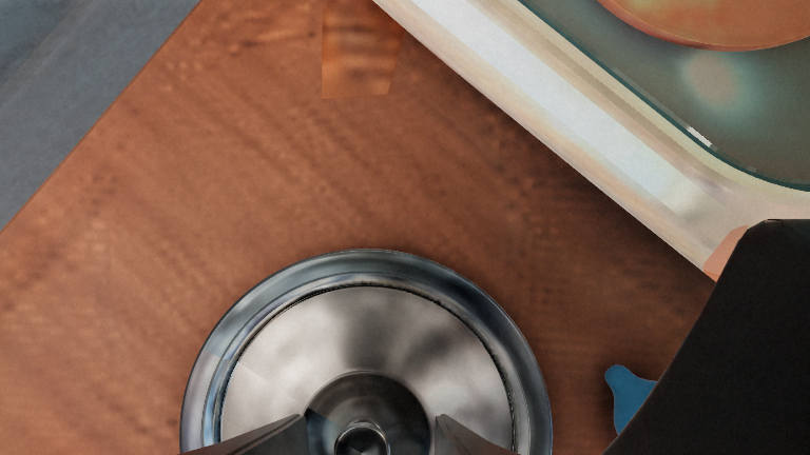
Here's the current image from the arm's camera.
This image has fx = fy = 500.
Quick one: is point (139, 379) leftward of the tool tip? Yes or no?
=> Yes
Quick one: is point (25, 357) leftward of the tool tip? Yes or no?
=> Yes
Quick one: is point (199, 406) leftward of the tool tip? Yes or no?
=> Yes
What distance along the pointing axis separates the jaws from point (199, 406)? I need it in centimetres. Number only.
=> 1
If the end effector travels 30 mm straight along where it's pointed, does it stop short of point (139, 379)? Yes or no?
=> No
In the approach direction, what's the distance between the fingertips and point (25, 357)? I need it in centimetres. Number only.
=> 2
